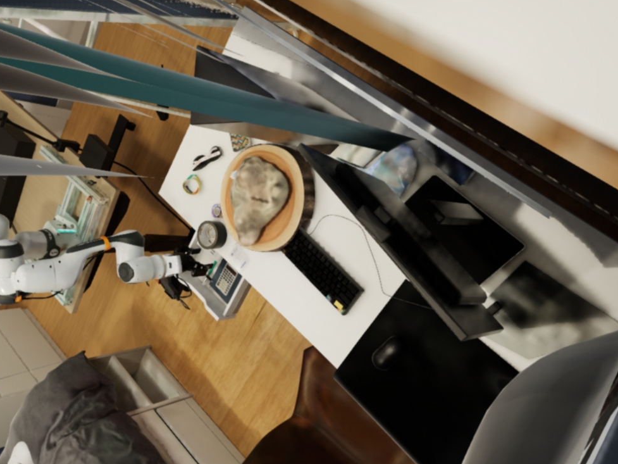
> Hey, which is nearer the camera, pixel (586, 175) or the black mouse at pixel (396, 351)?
the black mouse at pixel (396, 351)
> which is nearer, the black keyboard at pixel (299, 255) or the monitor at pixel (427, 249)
the monitor
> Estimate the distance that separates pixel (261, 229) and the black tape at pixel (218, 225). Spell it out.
twenty-four centimetres
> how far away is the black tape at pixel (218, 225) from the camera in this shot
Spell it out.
one hundred ninety-six centimetres
